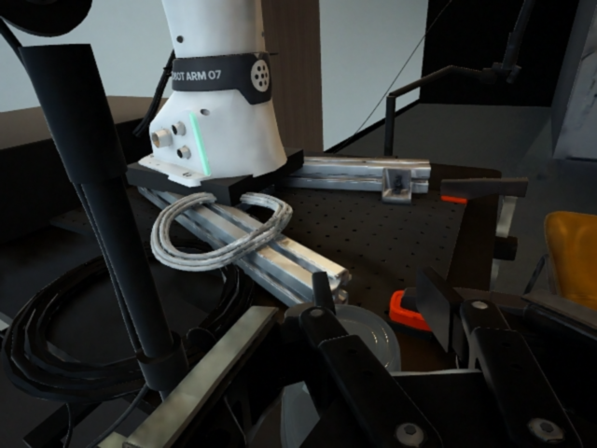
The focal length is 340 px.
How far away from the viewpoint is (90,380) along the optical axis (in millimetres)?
245

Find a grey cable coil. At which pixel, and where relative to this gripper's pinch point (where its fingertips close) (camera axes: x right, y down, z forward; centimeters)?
(277,220), offset (-5.6, -3.3, 17.0)

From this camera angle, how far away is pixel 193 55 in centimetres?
38.2

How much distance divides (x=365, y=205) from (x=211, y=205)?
0.214 metres

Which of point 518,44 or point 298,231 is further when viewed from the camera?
point 518,44

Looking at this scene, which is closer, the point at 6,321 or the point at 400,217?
the point at 6,321

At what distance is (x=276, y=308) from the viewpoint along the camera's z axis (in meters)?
0.116

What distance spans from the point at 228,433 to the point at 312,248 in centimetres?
32.5

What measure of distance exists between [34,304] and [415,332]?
1.142 ft

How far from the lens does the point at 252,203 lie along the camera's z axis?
421 millimetres

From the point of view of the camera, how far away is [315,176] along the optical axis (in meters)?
0.548

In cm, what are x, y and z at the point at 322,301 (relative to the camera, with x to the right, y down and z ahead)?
(0.9, 3.0, 13.2)

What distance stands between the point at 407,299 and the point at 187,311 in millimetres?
191

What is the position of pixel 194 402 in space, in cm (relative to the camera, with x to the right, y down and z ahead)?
(-2.3, 3.9, 7.6)

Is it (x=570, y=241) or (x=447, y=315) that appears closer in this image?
(x=447, y=315)

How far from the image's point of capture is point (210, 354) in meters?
0.092

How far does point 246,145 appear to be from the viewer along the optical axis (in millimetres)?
422

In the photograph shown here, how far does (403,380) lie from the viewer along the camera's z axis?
89 mm
